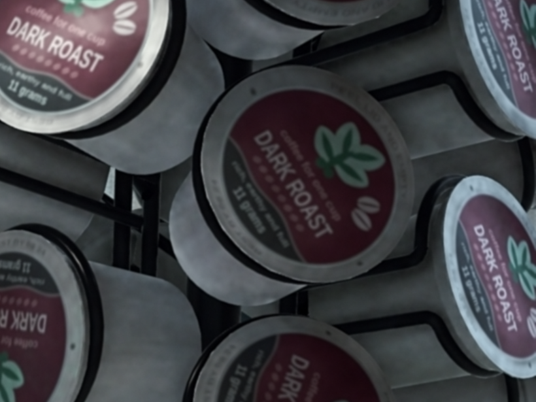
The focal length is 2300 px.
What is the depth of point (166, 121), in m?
0.520
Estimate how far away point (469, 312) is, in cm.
53.7
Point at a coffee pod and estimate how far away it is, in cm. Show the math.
Location: (307, 134)
Edges: (257, 73), (358, 274)
Size in pixels = √((358 − 257)² + (274 − 73)²) = 225 px
True size ≈ 5.0 cm
Depth = focal length × true size ÷ size in pixels = 2300 × 5.0 ÷ 225 = 51.1 cm
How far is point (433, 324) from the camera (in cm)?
53.9
